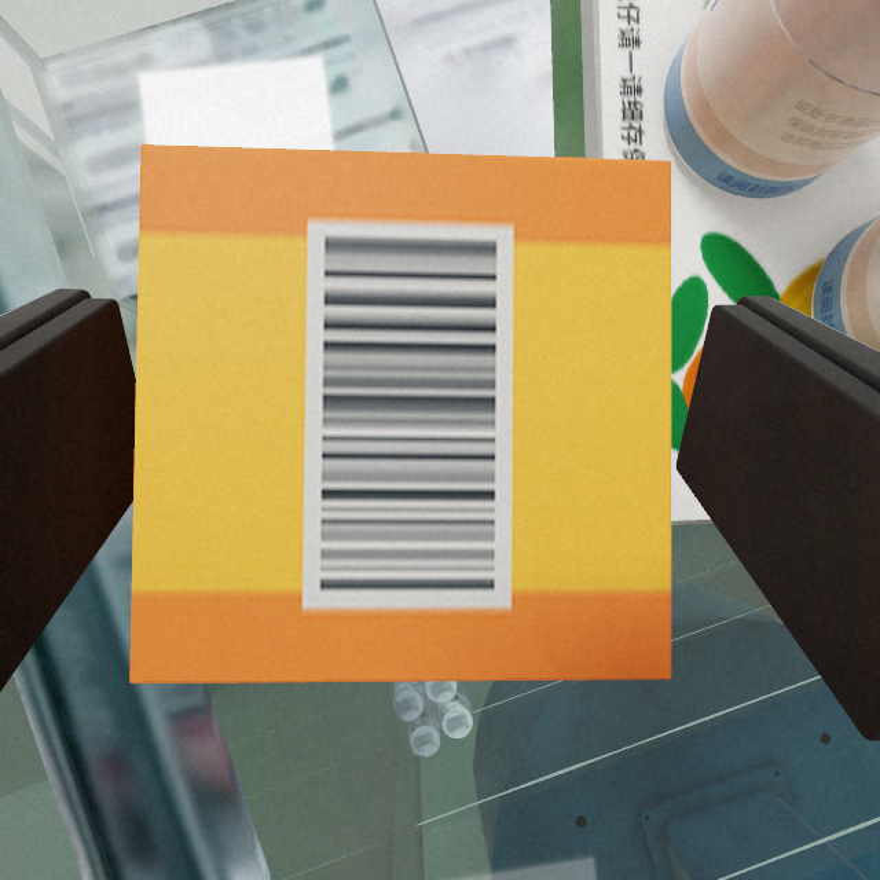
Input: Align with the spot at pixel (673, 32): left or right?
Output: right
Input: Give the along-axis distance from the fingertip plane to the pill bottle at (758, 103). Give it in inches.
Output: about 1.9 in
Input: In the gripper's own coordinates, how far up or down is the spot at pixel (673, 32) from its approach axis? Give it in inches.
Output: up: 1.7 in
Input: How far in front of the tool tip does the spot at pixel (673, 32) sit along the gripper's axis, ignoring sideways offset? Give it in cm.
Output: about 8.9 cm
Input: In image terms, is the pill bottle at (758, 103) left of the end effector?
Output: no
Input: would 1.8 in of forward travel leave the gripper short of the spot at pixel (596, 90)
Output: yes
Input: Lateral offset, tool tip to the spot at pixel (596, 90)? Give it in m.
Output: right: 0.039 m
